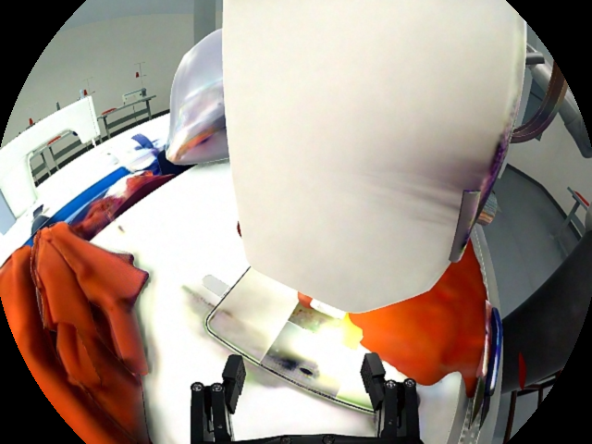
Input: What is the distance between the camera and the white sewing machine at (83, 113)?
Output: approx. 36 centimetres
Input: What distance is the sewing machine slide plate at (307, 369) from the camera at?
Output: approx. 13 centimetres
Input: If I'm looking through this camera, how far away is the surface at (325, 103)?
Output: approx. 4 centimetres
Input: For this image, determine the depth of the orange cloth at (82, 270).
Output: approx. 13 centimetres
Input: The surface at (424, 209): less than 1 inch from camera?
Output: no
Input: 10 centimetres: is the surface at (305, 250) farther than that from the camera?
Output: no
